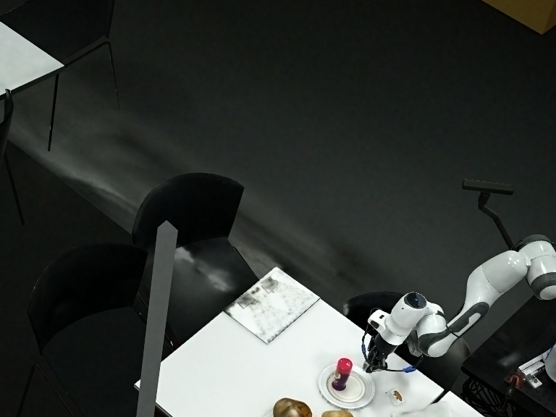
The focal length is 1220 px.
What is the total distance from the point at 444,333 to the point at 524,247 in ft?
1.178

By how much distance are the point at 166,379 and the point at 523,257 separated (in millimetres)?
1213

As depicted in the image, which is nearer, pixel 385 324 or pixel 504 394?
pixel 385 324

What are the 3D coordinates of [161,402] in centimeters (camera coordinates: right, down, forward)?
(-37.5, 62.2, 391.7)

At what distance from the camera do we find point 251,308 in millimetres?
4243

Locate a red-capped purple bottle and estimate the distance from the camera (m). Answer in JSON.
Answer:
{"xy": [337, 382], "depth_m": 4.022}

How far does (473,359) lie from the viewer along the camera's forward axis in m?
4.227

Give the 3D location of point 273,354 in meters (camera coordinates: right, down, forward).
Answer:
(-0.016, 0.493, 4.122)

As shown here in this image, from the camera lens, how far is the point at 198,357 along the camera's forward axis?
406.7 cm

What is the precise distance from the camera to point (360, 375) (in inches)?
161.59

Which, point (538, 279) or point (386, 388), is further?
point (386, 388)

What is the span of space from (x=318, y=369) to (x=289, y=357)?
0.346ft

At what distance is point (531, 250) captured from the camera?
3.719 metres

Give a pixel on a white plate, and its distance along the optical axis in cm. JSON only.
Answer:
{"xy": [363, 385], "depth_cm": 408.2}

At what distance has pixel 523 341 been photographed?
431.6 cm

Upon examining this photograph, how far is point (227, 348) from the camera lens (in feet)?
13.487

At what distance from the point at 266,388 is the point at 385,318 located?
0.469 metres

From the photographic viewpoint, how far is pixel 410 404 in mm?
4058
